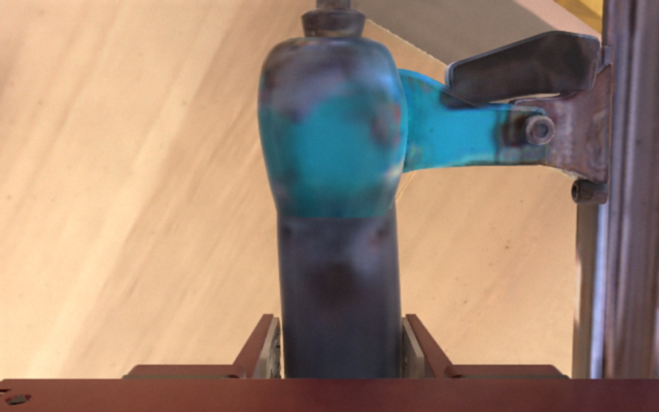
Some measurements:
Which is nearer in depth, point <228, 409> or point <447, 286>?
A. point <228, 409> B. point <447, 286>
A
i need the depth for point <42, 222>
A. 141 mm B. 70 mm C. 282 mm
C
Work out how far point <541, 84> is from the camera's viewpoint.
A. 236 mm B. 166 mm
B
please estimate depth for point <295, 59>
A. 86 mm B. 47 mm C. 26 mm D. 155 mm
D
Can you tell how far point <140, 238> is from the camera?
A. 156 mm B. 296 mm
B
Need depth of point <105, 278> from the camera.
A. 542 mm B. 302 mm
B
